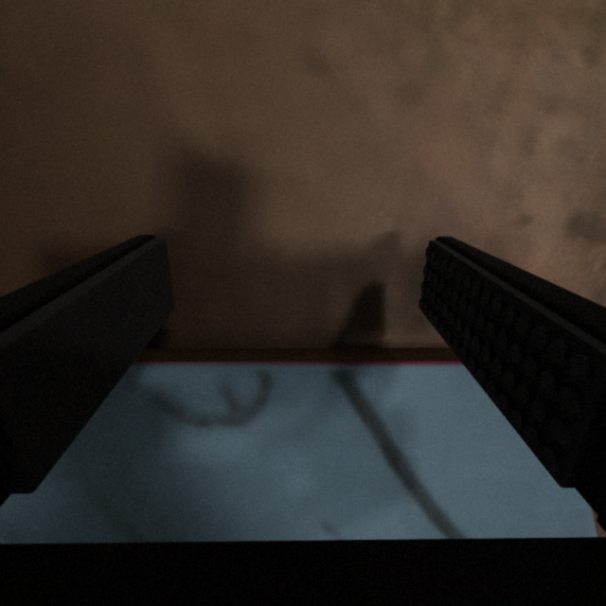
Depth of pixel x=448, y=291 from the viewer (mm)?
About 86 millimeters.
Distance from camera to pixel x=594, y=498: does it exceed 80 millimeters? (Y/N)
N.
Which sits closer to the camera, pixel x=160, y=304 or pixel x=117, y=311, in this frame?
Pixel x=117, y=311.
